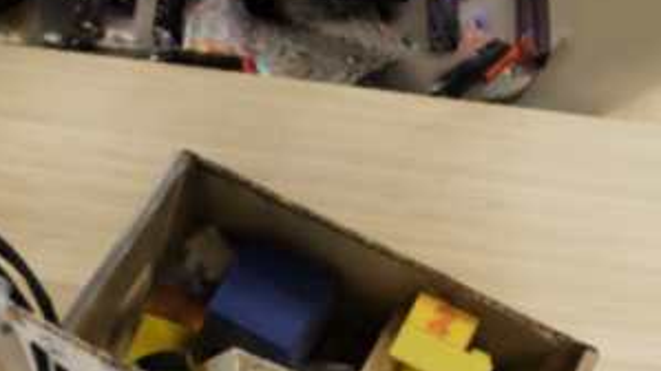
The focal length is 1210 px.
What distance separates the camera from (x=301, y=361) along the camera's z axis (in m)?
0.658

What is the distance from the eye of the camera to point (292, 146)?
75.1 cm

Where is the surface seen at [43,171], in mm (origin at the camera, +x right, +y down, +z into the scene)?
(-177, -9, 735)

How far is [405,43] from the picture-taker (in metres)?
0.959

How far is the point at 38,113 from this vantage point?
0.756 metres

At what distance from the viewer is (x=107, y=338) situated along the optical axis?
62.8cm

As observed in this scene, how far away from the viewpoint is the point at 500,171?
748 mm

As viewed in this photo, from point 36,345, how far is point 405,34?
57.6 centimetres

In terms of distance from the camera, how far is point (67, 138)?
74.8 cm

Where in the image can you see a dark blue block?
(266, 323)

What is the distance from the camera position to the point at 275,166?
2.438ft

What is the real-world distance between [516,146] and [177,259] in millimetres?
229

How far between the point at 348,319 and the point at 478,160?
0.464ft

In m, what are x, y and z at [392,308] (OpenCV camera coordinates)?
(0.033, 0.066, 0.644)
